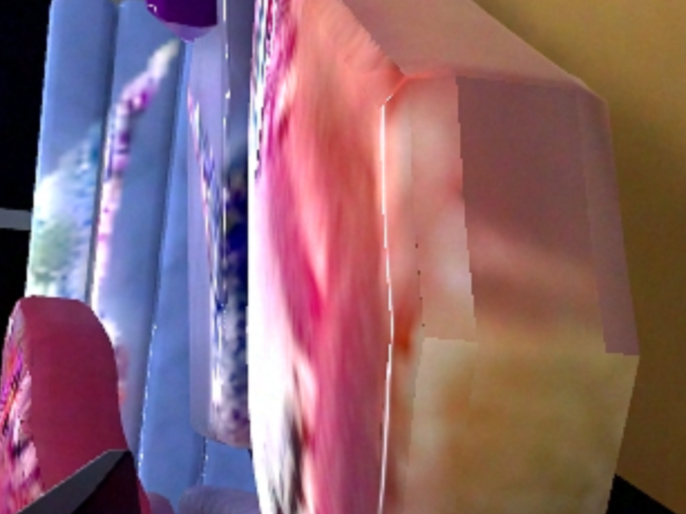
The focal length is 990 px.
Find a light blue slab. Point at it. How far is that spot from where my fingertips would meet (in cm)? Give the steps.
Where the fingertips would meet: pixel (336, 491), depth ≈ 11.4 cm
Light blue slab: pixel (77, 43), depth ≈ 82.6 cm
Forward = object depth − fingertip depth = 82.6 − 11.4 = 71.2 cm
Right of the fingertips ≈ -17.8 cm
Down from the fingertips ≈ -16.5 cm
Distance = √(forward² + right² + down²) = √(71.2² + (-17.8)² + (-16.5)²) = 75.2 cm
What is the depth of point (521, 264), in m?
0.077
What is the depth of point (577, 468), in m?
0.081
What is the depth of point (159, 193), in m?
0.863
